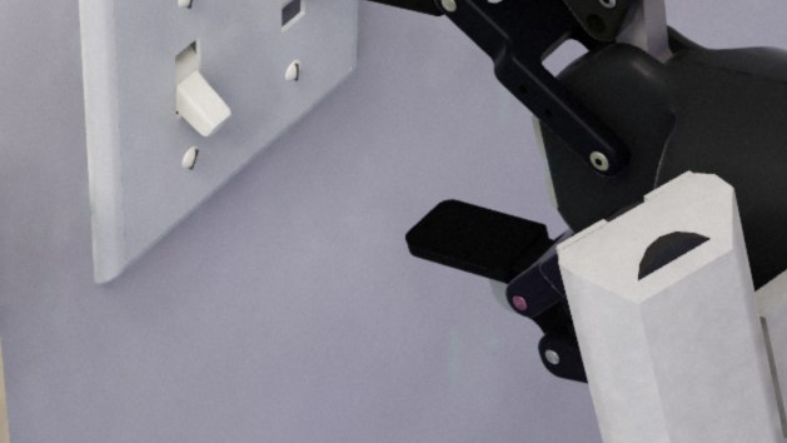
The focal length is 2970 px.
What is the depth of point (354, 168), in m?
0.94
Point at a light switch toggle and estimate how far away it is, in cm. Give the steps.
Pixel: (204, 103)
Opposite edges: (176, 104), (208, 85)
Apparent size = sqrt((208 - 176)^2 + (104 - 85)^2) = 37 px
Physical size: about 1.0 cm
Distance = focal length * physical size / apparent size = 2970 * 1.0 / 37 = 80.3 cm
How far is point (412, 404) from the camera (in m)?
1.06
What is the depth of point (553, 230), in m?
1.10
